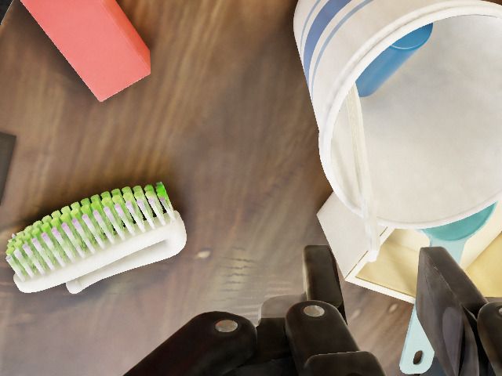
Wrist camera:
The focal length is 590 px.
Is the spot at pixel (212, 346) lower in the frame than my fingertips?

yes

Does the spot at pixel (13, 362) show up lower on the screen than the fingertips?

yes

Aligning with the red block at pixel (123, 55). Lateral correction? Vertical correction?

left by 94 millimeters, then up by 54 millimeters

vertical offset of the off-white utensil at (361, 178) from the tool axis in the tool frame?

up by 14 millimeters

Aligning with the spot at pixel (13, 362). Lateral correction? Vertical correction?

left by 202 millimeters, then down by 160 millimeters

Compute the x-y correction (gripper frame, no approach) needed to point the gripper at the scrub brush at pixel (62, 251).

left by 149 millimeters, then down by 63 millimeters

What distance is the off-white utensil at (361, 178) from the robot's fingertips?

57 millimeters

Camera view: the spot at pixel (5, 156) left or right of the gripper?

left

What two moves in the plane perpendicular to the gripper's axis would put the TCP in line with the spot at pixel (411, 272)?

right by 62 millimeters, then down by 83 millimeters

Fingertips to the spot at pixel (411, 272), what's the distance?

210 millimeters

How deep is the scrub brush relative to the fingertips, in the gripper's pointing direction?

165 millimeters

